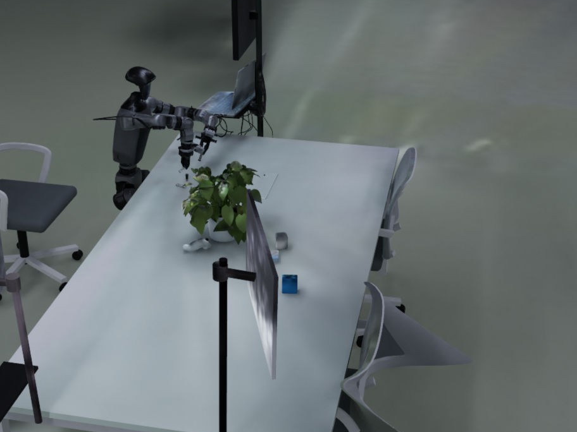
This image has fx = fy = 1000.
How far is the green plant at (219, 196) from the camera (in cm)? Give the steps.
Physical size ~ 33.3 cm
Edge pixels: (210, 236), (227, 164)
Size in pixels = sqrt((227 - 210)**2 + (236 - 164)**2) = 74 px
Distance = focal length * physical size / size in pixels = 1000 * 33.3 / 74 = 450.0 cm
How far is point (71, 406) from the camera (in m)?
3.37
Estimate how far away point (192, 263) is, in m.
4.21
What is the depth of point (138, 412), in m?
3.34
